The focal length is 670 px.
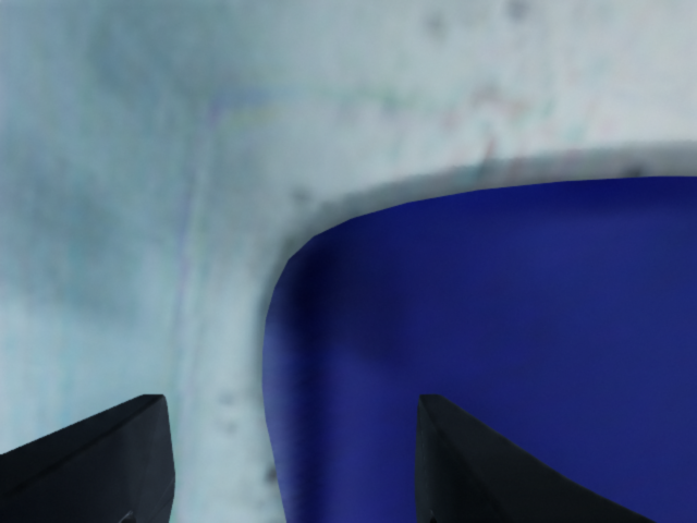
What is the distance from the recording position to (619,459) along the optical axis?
0.314 ft

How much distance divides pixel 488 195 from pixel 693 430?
0.146 ft

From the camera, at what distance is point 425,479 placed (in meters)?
0.074

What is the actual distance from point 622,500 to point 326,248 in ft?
0.188

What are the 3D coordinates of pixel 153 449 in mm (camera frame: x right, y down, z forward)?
(-22, 21, 76)

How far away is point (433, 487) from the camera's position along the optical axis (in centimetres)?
6.6

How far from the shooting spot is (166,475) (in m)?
0.081

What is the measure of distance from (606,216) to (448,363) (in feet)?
0.094

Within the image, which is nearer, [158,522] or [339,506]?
[158,522]

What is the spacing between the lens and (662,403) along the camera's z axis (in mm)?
92

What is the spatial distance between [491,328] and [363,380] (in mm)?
20

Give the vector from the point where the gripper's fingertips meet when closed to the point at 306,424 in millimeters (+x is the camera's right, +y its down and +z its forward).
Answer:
(1, 2, 16)

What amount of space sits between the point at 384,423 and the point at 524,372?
21mm

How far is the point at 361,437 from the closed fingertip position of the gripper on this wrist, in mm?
18

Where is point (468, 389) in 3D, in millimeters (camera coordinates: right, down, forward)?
(17, 18, 95)

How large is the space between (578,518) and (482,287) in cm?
5.0

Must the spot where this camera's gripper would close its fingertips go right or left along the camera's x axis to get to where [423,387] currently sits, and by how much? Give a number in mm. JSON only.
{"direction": "right", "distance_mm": 17}

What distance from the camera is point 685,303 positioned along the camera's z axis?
8.7cm

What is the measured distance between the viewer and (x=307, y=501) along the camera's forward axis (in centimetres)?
10.5

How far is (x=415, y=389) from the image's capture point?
9.6 cm

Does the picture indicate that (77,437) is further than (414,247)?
No

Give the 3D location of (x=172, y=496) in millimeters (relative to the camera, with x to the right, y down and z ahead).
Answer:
(-22, 29, 84)

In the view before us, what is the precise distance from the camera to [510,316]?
0.297 ft

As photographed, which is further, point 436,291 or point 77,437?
point 436,291

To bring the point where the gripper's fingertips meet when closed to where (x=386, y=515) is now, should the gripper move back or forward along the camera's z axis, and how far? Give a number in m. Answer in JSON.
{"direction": "forward", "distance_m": 0.020}
